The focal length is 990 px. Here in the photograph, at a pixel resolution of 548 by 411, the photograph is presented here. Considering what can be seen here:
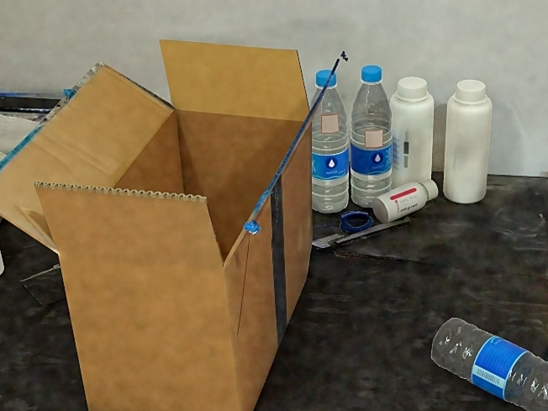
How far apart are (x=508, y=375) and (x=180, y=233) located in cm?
41.6

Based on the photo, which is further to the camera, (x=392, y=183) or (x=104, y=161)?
(x=392, y=183)

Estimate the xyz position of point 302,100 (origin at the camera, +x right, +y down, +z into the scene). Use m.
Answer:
(0.037, -0.136, 1.273)

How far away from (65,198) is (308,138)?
391 mm

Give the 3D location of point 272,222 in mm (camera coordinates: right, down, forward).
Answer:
(-1, 20, 1158)

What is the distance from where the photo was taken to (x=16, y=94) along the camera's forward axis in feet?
5.497

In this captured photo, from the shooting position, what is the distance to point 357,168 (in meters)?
1.497

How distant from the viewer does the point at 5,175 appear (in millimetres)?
1079

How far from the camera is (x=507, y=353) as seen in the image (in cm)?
112.7

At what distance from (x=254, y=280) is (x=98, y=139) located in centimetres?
26.7

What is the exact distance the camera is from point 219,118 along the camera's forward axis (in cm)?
131.6

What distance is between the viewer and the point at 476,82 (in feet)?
4.805

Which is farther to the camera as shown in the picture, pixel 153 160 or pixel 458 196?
pixel 458 196

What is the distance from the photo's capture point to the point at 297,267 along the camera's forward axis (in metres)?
1.310

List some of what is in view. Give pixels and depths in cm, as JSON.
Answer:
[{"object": "tall white bottle", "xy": [459, 186], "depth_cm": 151.2}, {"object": "standing water bottle", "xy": [369, 124], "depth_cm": 145.1}, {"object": "big brown cardboard box", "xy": [230, 195], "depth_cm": 137.6}, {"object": "black phone", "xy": [35, 108], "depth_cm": 160.6}]

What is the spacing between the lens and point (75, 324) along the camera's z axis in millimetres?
1095

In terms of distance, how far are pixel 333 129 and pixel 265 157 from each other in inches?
6.17

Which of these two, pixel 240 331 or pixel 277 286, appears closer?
pixel 240 331
